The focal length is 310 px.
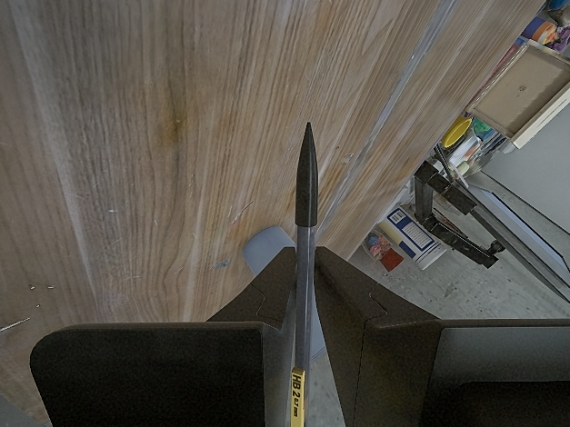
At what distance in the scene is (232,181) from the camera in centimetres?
31.2

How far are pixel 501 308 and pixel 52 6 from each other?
62.68 inches

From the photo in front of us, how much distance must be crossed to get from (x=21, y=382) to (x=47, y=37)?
0.39 meters

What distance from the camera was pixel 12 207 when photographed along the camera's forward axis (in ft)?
0.65

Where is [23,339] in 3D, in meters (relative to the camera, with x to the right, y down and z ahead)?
(-0.254, 0.122, 0.295)

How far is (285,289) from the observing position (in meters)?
0.07

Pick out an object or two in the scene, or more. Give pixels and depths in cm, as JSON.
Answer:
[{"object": "wooden box", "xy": [535, 97], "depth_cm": 55.0}]

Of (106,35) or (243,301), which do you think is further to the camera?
(106,35)

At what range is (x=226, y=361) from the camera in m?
0.04

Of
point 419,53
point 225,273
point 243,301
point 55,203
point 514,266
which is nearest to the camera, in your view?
point 243,301

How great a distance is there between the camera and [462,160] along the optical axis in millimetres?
1096

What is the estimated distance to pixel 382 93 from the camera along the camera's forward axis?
362 millimetres

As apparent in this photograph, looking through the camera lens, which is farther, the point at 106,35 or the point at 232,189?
the point at 232,189

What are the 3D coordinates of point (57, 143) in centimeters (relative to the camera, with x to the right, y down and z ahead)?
(-13.9, -4.2, 18.5)

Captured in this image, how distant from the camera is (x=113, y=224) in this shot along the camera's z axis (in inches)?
10.18

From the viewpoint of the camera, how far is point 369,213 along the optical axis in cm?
68.7

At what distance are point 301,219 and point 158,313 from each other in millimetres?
399

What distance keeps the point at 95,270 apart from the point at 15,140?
0.496 feet
